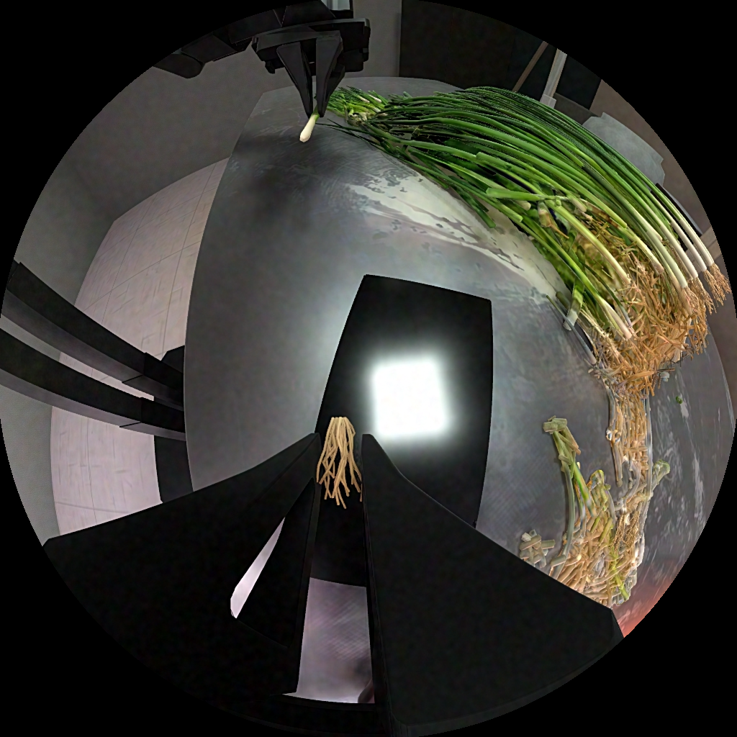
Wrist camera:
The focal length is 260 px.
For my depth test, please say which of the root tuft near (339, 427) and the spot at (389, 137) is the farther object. spot at (389, 137)
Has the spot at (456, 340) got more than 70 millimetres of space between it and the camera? Yes
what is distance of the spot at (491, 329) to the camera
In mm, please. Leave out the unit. 143
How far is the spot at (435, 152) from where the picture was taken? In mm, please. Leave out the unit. 224
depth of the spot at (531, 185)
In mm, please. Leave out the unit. 134
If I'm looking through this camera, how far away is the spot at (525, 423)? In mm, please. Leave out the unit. 127
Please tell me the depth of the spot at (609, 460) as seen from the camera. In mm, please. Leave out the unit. 114
